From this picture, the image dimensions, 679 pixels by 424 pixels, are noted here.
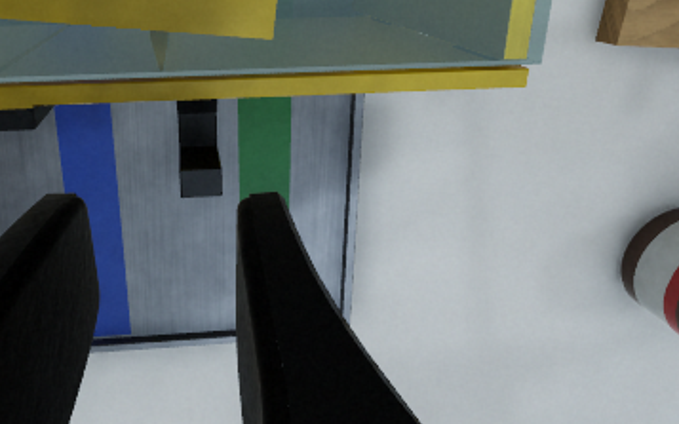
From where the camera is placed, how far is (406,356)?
0.228m

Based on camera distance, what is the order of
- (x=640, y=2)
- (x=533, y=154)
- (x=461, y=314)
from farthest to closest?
(x=461, y=314) > (x=533, y=154) > (x=640, y=2)

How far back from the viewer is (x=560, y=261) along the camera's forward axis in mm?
226

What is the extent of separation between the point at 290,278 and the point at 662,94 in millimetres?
187

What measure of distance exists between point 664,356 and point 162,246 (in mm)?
203

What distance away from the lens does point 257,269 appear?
0.063 meters

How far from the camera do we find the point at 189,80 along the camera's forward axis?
78mm

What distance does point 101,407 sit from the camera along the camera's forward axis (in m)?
0.204

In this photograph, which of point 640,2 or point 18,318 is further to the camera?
point 640,2

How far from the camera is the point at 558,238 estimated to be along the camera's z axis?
221mm

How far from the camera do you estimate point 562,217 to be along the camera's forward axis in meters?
0.218

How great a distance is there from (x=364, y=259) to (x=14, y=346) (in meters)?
0.156

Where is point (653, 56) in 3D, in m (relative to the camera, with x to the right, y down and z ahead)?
(0.097, -0.051, 0.199)

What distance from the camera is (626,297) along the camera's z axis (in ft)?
0.790

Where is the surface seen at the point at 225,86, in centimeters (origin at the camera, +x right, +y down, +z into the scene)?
(-1.7, -1.8, 8.0)

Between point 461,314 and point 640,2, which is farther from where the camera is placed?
point 461,314

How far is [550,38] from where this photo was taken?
0.187 meters

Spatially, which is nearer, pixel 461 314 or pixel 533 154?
pixel 533 154

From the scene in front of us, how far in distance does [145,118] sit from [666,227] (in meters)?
0.179

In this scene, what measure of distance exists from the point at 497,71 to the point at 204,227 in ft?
0.367

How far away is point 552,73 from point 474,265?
7.0 centimetres

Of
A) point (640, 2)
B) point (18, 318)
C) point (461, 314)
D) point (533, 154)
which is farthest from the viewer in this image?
point (461, 314)

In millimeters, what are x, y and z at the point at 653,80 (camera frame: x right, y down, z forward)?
(99, -44, 203)
